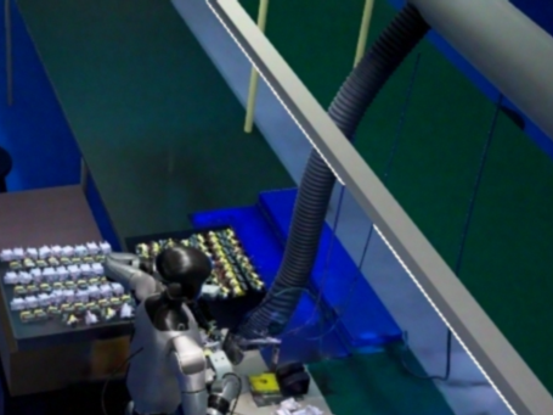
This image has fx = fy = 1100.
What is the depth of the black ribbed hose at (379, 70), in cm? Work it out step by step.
Real size ≈ 8.6 cm
Opposite edges: (361, 58), (390, 78)
Apparent size = √((390 − 361)² + (78 − 58)²) = 35 px
Distance from the camera = focal length × real size ÷ apparent size = 1100 × 8.6 ÷ 35 = 270.3 cm
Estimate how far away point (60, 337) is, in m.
3.394
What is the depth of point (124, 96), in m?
4.416
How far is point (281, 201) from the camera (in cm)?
382.6
